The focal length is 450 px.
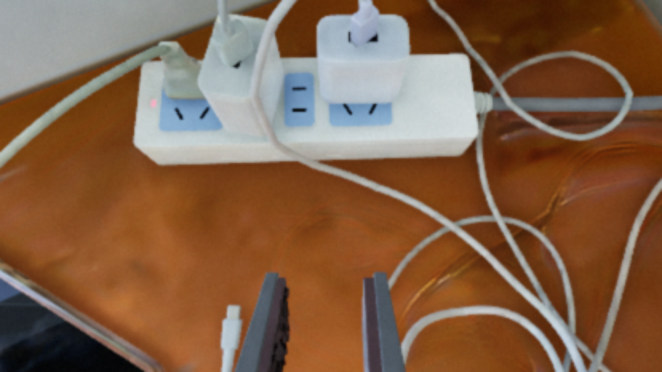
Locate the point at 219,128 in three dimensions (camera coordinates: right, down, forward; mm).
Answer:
(-58, -31, 238)

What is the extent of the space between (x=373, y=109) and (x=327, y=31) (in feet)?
0.177

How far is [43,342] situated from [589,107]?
309 millimetres

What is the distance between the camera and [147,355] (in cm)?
23.6

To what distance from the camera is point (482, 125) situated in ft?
0.837

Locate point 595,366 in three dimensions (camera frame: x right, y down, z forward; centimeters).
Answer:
(11.8, 8.0, 20.0)

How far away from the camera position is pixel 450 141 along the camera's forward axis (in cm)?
23.9

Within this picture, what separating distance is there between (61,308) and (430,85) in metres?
0.224

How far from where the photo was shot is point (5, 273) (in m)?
0.239

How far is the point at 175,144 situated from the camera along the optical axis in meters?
0.236

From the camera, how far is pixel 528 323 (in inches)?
9.07

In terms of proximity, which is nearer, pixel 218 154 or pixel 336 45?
pixel 336 45

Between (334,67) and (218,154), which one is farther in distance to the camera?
(218,154)

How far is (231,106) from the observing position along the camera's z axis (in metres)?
0.203

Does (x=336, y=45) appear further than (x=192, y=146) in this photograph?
No

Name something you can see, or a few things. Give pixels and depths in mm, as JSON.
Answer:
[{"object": "usb plug", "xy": [242, 47], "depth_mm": 188}, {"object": "white charger", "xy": [350, 75], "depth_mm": 209}, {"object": "charging cable plug", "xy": [231, 320], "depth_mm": 238}]

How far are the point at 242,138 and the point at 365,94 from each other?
6.8 cm

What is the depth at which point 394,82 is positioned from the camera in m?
0.216
